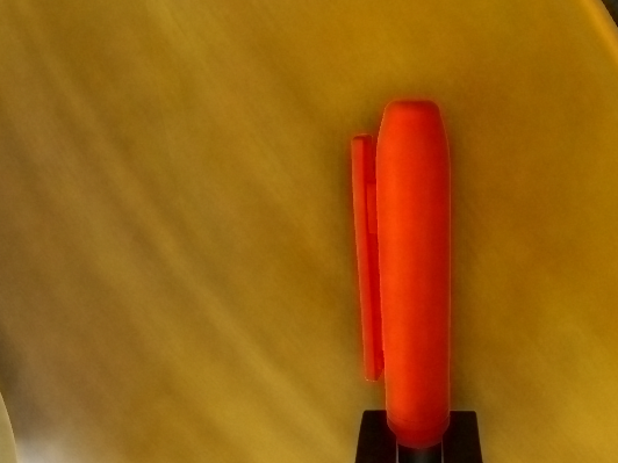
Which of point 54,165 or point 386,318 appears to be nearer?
point 386,318

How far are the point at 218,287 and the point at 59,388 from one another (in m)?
0.068

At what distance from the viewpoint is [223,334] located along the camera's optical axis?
0.380 feet

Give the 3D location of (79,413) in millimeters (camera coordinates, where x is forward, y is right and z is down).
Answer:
(137, -69, 55)

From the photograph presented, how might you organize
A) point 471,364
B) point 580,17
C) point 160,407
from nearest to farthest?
point 580,17
point 471,364
point 160,407

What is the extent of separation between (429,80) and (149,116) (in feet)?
0.189

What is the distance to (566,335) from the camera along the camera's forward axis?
0.100 m

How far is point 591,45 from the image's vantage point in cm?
8.0

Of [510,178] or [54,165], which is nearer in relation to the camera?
[510,178]

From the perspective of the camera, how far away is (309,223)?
0.103 meters

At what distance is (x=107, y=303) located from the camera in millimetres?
121

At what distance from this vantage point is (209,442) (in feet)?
0.423

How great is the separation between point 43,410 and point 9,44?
104mm

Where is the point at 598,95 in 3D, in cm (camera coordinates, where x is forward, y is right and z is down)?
(8.3, 5.4, -2.5)

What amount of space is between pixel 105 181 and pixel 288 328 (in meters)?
0.052

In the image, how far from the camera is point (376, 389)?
0.113 meters

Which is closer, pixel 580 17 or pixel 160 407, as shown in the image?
pixel 580 17

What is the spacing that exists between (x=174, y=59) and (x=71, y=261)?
5.7 centimetres

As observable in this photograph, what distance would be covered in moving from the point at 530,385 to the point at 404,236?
0.188 feet

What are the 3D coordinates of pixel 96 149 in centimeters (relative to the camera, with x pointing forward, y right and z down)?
(10.8, -4.8, -1.6)

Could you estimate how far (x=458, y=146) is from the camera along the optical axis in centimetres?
9.2

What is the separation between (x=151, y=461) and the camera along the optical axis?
0.450ft

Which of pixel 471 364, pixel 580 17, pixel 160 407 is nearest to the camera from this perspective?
pixel 580 17
